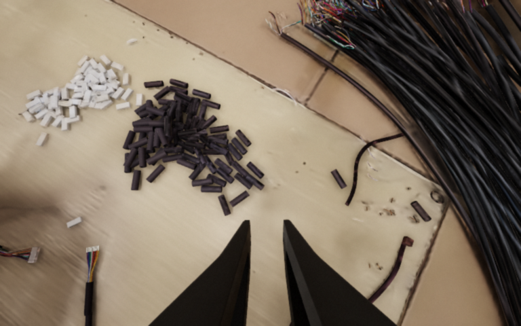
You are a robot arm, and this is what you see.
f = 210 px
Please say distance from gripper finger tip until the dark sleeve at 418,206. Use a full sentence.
The straight-line distance between the gripper tips and the dark sleeve at 418,206 is 180mm.

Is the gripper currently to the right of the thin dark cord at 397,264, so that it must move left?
No

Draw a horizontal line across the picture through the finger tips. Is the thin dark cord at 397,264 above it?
No.

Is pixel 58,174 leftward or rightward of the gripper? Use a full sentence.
In the photo, pixel 58,174 is found to the left of the gripper.

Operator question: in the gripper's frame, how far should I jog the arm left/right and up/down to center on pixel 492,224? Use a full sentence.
The alignment correction needed for pixel 492,224 in the gripper's own frame is 201mm to the right and 51mm down.

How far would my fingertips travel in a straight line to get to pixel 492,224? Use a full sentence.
The distance from the fingertips to pixel 492,224 is 215mm.

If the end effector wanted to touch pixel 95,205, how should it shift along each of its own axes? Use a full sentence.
The hand-frame displacement from the fingertips to pixel 95,205 is 171mm to the left, 54mm down and 85mm forward.

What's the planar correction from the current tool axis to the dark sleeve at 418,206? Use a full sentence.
The in-plane displacement from the gripper axis to the dark sleeve at 418,206 amounts to 151mm to the right and 51mm down.

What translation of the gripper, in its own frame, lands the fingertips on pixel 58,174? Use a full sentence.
The hand-frame displacement from the fingertips to pixel 58,174 is 218mm to the left, 30mm down and 107mm forward.

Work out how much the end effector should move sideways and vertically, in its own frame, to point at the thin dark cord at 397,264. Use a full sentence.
To center the thin dark cord at 397,264 on the tool axis, the gripper moves 125mm to the right and 92mm down.

